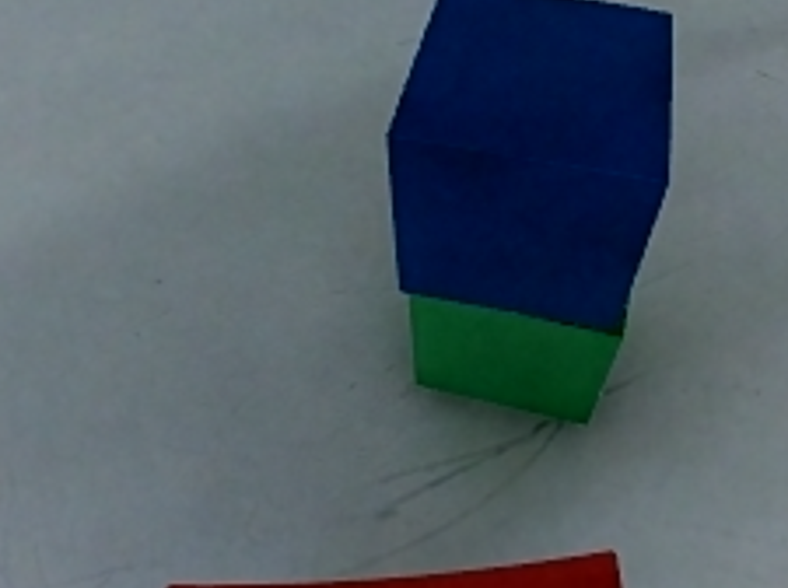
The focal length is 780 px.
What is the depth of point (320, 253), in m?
0.24
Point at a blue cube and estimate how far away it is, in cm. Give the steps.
Position in the image: (488, 110)
Edges: (388, 129), (668, 175)
Apparent span = √((668 − 388)² + (175 − 129)²) = 284 px
Actual span ≈ 4.9 cm
Depth = focal length × actual span / apparent span = 780 × 4.9 / 284 = 13.5 cm
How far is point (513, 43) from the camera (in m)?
0.15
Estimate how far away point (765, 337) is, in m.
0.23
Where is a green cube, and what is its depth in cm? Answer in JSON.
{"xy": [572, 365], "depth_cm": 18.4}
